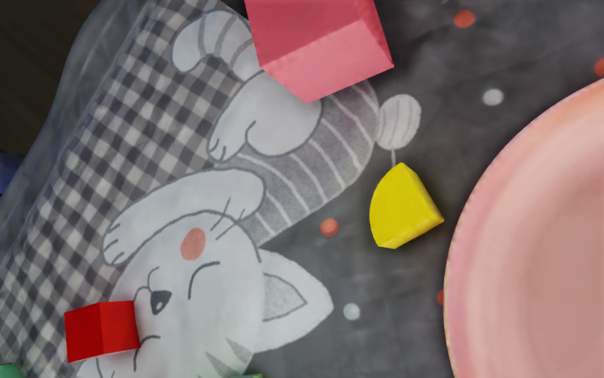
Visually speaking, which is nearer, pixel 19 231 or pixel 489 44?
pixel 489 44

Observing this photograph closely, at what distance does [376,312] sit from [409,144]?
0.086m

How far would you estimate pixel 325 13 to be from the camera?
209mm

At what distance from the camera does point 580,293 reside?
0.207 m

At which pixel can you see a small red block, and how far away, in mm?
[107,326], 288 mm

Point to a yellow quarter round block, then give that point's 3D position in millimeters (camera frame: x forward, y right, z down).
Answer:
[400, 218], at (219, 44, 13)

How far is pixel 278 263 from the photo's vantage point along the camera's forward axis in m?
0.271

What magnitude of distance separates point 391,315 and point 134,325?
0.164 meters

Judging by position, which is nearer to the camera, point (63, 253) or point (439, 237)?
point (439, 237)

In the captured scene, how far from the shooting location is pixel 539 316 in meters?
0.212

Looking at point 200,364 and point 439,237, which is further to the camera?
point 200,364

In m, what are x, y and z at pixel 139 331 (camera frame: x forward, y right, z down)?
(0.306, -0.102, 0.089)

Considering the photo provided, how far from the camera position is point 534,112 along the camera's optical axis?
0.746 feet

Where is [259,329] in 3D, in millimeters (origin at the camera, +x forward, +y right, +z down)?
(270, -23, 77)

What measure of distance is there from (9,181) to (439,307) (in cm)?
56.5

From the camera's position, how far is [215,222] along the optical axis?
0.294m

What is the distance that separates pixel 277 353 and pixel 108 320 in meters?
0.105

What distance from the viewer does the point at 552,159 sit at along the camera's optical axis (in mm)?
215

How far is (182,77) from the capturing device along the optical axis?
1.068 ft
